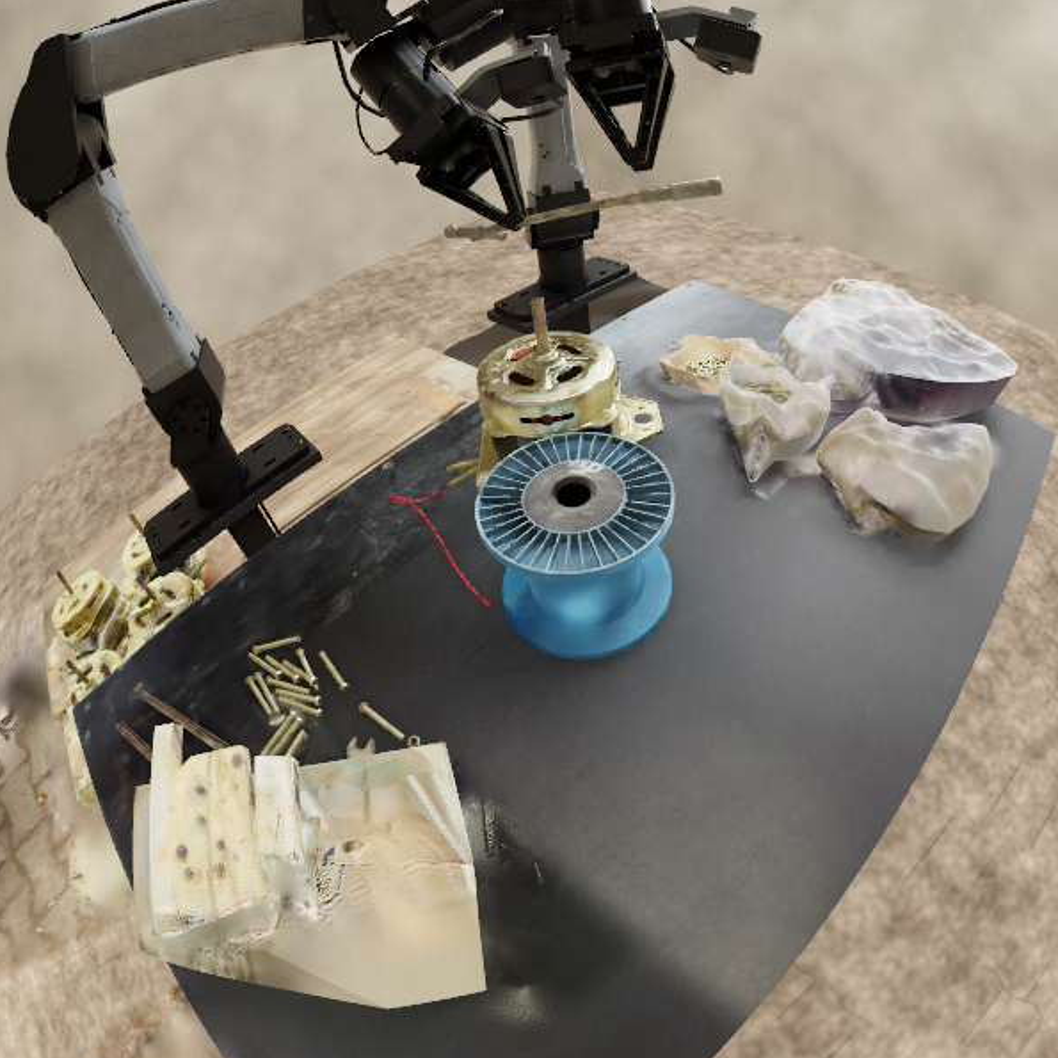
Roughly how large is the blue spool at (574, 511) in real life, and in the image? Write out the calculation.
Actual size ~ 15.5 cm
Endpoints: (574, 432), (574, 659)
Apparent size = 659 - 432 = 227 px
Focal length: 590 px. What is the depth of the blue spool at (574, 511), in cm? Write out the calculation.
Distance from the camera = focal length * actual size / apparent size = 590 * 15.5 / 227 = 40.3 cm
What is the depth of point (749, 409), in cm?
49.7
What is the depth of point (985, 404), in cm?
51.9
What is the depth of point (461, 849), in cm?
30.3
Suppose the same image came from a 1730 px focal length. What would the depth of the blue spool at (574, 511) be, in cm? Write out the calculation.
Distance from the camera = focal length * actual size / apparent size = 1730 * 15.5 / 227 = 118.1 cm
